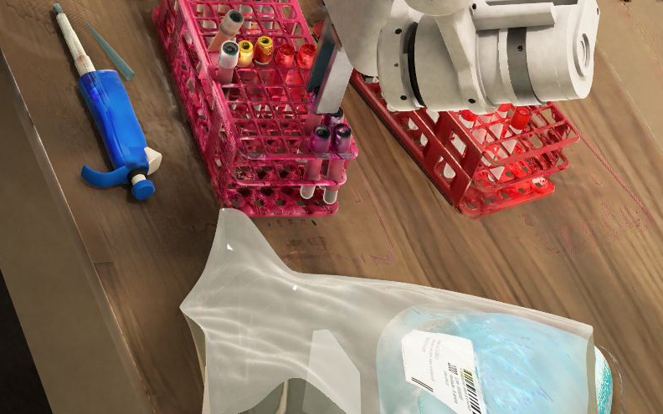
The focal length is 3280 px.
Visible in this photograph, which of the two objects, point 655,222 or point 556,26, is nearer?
point 556,26

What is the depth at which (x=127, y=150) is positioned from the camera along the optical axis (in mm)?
2704

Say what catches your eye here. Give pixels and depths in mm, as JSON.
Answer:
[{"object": "pink tube rack", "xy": [228, 172], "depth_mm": 2705}, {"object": "red tube rack", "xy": [473, 155], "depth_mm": 2777}]

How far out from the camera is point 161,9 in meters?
2.842

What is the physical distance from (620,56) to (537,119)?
0.747 meters

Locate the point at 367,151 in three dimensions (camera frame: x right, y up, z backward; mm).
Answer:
(31, 48, -2829)

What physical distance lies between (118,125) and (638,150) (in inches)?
19.83

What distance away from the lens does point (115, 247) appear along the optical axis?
265.5 cm

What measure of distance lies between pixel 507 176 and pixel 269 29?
244 millimetres

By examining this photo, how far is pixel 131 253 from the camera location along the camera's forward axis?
265.6 cm

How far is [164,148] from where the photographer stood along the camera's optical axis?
9.033ft

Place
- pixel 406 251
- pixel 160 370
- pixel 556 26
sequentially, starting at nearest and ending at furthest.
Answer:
pixel 556 26
pixel 160 370
pixel 406 251

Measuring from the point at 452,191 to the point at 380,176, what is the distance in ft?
0.207

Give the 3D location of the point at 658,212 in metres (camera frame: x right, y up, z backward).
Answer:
(0.288, -0.004, -2.892)

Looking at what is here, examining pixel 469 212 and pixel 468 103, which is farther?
pixel 469 212

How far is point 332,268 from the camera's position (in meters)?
2.715

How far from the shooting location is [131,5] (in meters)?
2.866

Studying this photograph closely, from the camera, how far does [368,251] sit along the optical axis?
108.01 inches
